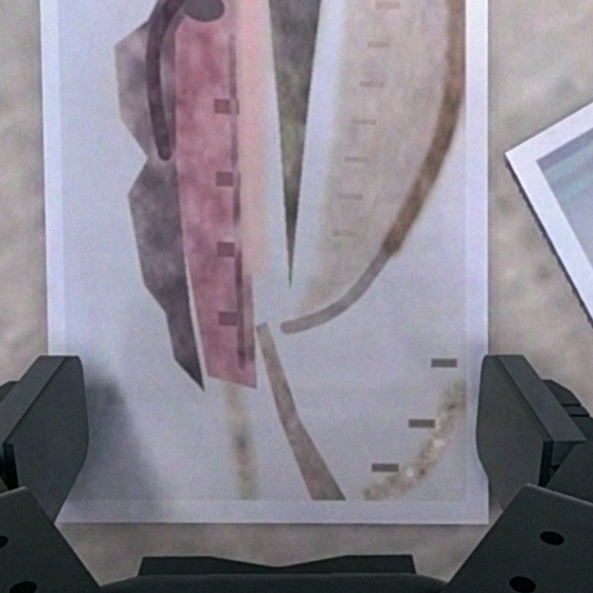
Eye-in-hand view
Which is closest to the camera between the point at (460, 453) and the point at (195, 558)?
[A] the point at (195, 558)
[B] the point at (460, 453)
A
From where this photo was taken, how far away is the point at (219, 392)?
[A] 9.1 centimetres
[B] 28.6 centimetres
[C] 16.1 centimetres
C
Looking at this photo, what's the depth of the point at (502, 134)?
[A] 9.3 centimetres
[B] 16.2 centimetres
[C] 5.3 centimetres
[D] 28.2 centimetres
B
Check whether the distance from the camera to the point at (327, 193) is below 9 centimetres.
[A] No
[B] Yes
A
How far is the point at (535, 309) from where the picture was taken?
[A] 9.6 centimetres
[B] 16.4 centimetres
B
Tell me the distance from the camera to the point at (184, 253).
[A] 16.0 centimetres
[B] 11.1 centimetres
A
Report the point-to-point distance between the point at (184, 253) and the point at (535, 309).
[A] 11.8 centimetres
[B] 7.5 centimetres
[C] 4.7 centimetres
B
